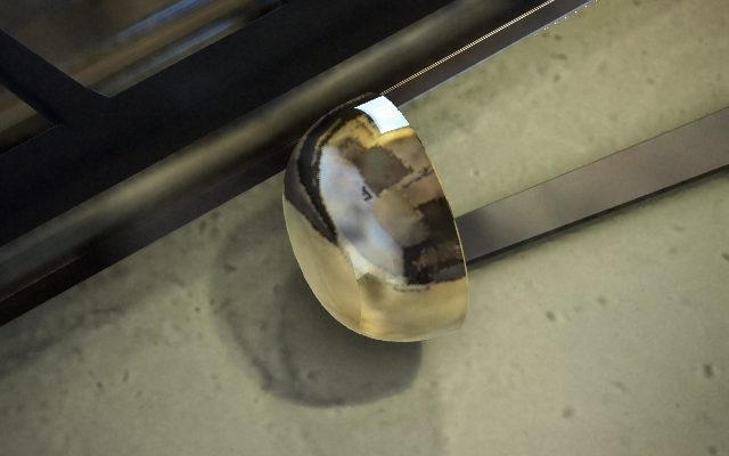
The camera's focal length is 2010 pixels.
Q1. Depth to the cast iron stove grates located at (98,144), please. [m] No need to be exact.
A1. Around 0.47m.

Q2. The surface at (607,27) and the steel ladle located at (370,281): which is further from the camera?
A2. the surface at (607,27)

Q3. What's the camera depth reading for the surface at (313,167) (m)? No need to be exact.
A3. Somewhere near 0.45m.

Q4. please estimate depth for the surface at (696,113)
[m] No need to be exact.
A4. Approximately 0.52m.

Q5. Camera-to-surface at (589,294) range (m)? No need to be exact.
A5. It's 0.50m away.

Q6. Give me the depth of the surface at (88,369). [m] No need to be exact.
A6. Estimated at 0.49m.

